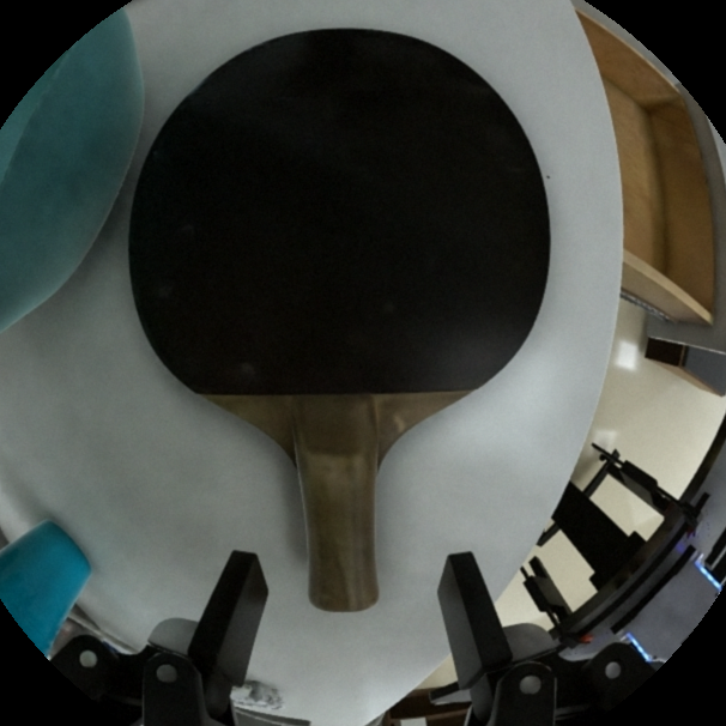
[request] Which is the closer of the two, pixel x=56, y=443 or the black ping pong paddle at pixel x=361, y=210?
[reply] black ping pong paddle at pixel x=361, y=210
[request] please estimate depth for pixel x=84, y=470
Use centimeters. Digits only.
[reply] 10.9
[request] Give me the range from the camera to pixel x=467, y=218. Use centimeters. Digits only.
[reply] 8.1
